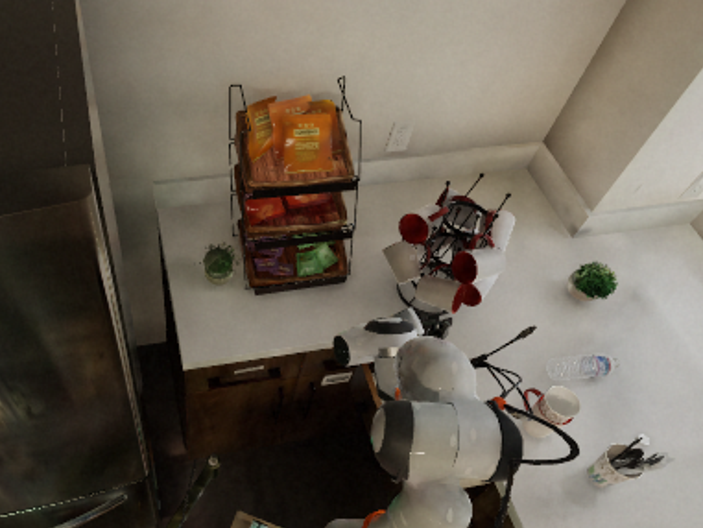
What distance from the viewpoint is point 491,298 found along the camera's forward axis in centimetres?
196.1

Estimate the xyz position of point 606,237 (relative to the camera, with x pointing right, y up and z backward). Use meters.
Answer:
(0.801, 0.065, -2.236)

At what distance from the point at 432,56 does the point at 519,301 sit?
0.770m

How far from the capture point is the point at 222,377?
1.709 meters

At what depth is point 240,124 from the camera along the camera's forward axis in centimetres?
163.8

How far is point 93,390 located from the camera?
105.6 cm

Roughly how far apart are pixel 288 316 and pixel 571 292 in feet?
2.896

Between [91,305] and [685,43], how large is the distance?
164.6 centimetres

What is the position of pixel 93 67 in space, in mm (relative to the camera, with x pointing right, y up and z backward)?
(-677, 497, -1493)

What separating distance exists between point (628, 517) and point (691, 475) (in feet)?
0.774

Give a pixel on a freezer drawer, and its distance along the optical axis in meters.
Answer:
[120, 512], 1.626 meters

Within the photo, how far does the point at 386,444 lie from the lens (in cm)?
87.0

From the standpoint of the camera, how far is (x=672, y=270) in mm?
2194

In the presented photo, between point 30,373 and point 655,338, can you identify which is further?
point 655,338

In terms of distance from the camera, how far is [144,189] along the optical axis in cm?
185.5

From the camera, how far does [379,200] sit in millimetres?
2139
